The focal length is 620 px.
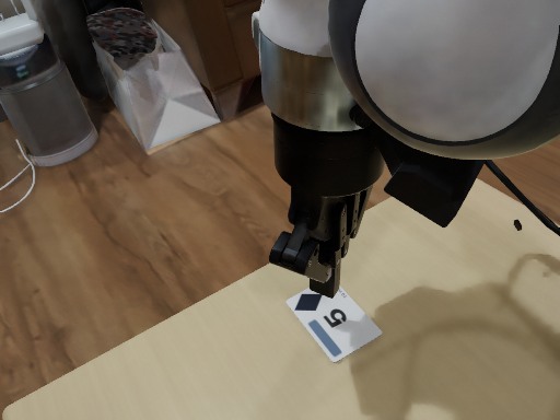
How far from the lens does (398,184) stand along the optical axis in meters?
0.327

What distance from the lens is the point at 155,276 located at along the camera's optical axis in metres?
1.324

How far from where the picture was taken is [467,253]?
55.4cm

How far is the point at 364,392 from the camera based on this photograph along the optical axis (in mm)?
465

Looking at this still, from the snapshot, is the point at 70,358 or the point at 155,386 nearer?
the point at 155,386

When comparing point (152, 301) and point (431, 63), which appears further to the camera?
point (152, 301)

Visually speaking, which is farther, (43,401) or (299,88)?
(43,401)

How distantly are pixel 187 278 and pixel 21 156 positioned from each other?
0.912 meters

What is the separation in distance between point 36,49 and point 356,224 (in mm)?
1458

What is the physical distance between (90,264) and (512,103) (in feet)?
4.316

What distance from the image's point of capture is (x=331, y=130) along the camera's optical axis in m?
0.352

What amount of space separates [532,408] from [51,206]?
1.449 metres

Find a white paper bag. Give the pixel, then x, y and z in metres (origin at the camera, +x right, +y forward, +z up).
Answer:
(167, 91), at (-0.312, 1.731, 0.330)

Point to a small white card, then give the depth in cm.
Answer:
(345, 334), 50.9 cm

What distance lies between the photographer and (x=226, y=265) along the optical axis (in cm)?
130.1

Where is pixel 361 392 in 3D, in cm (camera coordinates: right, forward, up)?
(6.1, 46.5, -13.6)

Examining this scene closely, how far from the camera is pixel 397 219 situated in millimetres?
611

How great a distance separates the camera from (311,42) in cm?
32.1

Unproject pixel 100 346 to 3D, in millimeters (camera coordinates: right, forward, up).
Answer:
(-346, 1196, -262)
